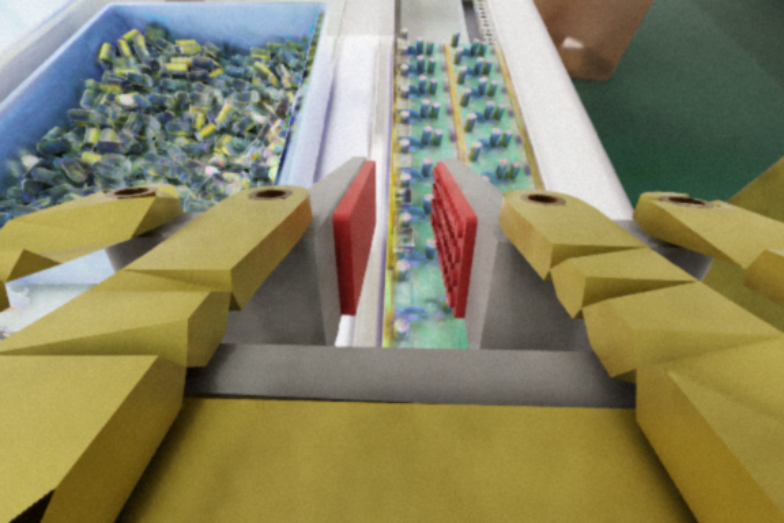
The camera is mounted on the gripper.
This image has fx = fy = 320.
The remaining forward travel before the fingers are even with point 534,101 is 17 cm.
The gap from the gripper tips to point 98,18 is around 25 cm.
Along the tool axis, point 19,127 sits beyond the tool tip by 6 cm.
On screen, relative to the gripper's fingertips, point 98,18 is higher.
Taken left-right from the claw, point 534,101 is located 10 cm to the right.
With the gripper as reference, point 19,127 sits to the left.
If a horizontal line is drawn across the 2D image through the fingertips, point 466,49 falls above it.
